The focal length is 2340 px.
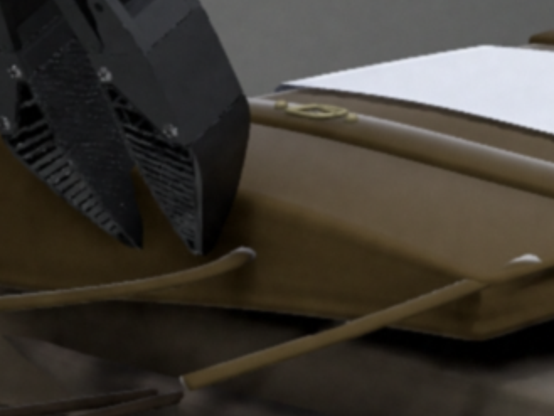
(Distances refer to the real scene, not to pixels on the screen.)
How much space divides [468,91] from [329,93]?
0.052 m

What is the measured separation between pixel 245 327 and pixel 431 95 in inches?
5.99

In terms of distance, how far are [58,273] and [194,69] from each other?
0.361ft

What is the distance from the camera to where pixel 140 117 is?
665 mm

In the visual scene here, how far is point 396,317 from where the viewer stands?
62.0 cm

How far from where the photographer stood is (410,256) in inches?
25.84

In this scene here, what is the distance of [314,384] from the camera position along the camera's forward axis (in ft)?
2.338

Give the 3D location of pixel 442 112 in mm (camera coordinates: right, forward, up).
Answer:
(58, 822, 34)

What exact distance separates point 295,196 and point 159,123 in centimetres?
6.0

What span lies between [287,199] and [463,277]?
0.236ft

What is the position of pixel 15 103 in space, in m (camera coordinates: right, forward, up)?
(-0.077, 0.690, 0.031)

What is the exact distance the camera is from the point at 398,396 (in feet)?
2.268

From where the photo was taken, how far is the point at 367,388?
0.698 meters

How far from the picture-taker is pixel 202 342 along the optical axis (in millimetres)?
736

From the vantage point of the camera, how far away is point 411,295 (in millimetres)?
659

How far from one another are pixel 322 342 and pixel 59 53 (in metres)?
0.136

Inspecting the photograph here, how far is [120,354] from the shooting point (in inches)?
30.08

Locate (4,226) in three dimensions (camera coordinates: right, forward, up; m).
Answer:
(-0.087, 0.745, -0.006)
